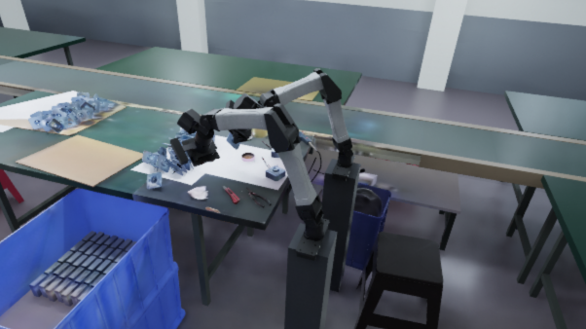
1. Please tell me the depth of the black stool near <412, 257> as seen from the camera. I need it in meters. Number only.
1.68
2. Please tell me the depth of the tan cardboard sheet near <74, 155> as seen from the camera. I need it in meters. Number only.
1.75
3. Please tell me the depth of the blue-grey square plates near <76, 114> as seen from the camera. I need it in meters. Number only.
2.05
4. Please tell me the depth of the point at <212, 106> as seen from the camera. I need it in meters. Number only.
2.34
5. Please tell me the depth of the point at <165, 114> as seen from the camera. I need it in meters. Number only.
2.20
